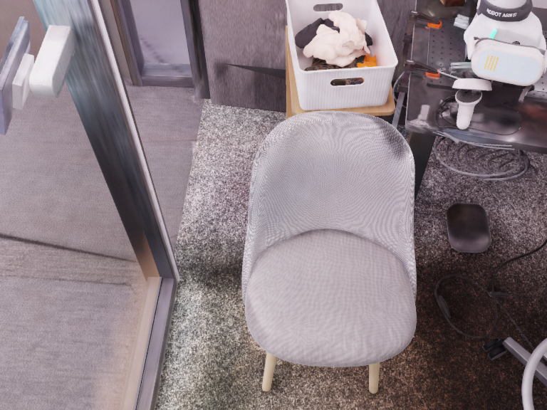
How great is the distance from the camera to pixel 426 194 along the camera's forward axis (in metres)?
2.404

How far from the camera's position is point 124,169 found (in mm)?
1591

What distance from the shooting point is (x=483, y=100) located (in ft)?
5.041

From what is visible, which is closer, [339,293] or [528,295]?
[339,293]

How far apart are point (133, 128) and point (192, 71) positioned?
117.6 cm

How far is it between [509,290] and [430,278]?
291 millimetres

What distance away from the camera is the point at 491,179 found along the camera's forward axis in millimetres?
1591

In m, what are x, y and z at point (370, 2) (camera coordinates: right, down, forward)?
(0.314, -0.660, 1.877)

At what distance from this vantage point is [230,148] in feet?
8.388

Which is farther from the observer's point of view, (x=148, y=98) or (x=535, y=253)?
(x=148, y=98)

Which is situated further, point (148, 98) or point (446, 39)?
point (148, 98)

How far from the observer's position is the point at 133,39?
258.9cm

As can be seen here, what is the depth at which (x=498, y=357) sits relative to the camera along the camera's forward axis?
2.000m

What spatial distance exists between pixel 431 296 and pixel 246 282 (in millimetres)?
838

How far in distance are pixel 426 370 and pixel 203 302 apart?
82.6cm

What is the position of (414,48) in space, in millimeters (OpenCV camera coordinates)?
(416, -463, 1706)

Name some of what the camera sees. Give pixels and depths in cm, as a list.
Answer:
- light pink clothing [349,38]: 175.1 cm
- headset [513,65]: 135.9 cm
- grey chair [319,169]: 157.5 cm
- hand controller [464,94]: 148.1 cm
- clamp [418,65]: 160.2 cm

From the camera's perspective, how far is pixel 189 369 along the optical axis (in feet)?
6.500
